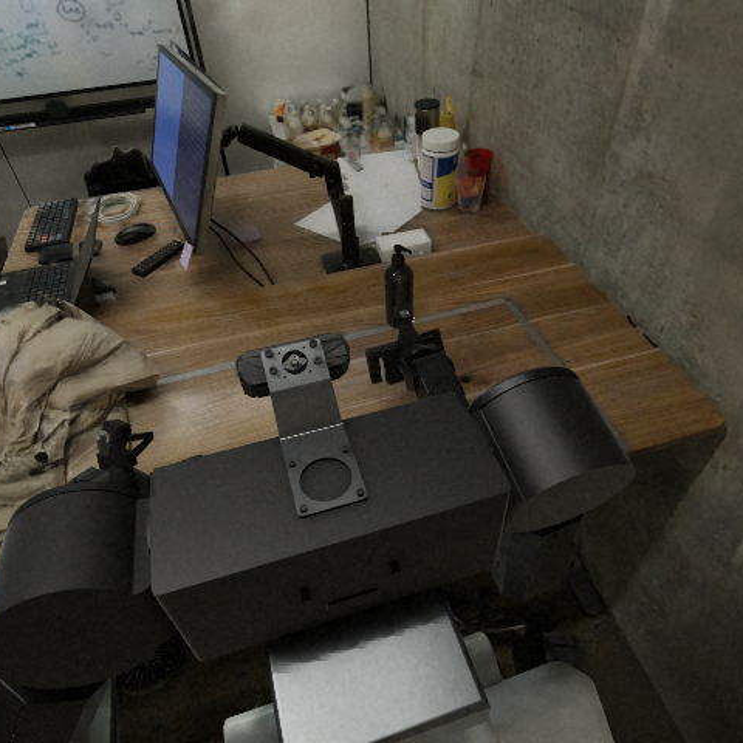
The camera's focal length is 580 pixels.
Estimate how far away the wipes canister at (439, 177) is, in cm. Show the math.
True size ~ 23.1 cm
Endpoints: (438, 208), (441, 126)
Apparent size = sqrt((441 - 438)**2 + (208 - 126)**2) = 82 px
Distance = focal length * true size / apparent size = 580 * 23.1 / 82 = 163.4 cm
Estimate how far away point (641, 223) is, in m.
1.216
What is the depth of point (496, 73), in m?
1.692
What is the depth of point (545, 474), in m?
0.455
